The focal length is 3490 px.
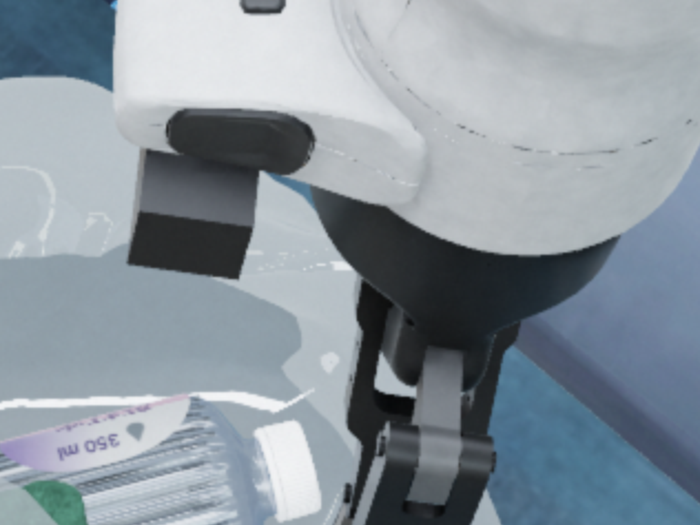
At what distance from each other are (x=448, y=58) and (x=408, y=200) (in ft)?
0.162

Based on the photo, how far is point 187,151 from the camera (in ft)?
2.455

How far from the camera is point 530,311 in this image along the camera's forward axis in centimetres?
79.8

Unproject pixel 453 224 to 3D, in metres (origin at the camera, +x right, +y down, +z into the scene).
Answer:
(0.022, -0.008, 0.748)

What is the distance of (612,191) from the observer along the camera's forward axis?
73.7 cm

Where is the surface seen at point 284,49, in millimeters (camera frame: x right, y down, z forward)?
(-14, -45, 734)

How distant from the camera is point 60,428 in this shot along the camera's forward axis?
44.61 inches

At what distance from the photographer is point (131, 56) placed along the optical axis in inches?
29.13

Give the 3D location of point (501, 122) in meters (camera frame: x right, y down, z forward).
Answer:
(0.031, -0.028, 0.710)

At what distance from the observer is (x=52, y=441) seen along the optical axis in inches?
44.27

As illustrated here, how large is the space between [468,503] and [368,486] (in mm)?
26

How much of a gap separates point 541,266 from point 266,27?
3.46 inches

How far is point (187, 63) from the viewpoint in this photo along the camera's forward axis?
28.98 inches

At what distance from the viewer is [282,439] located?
1.133m

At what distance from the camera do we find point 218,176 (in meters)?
0.755
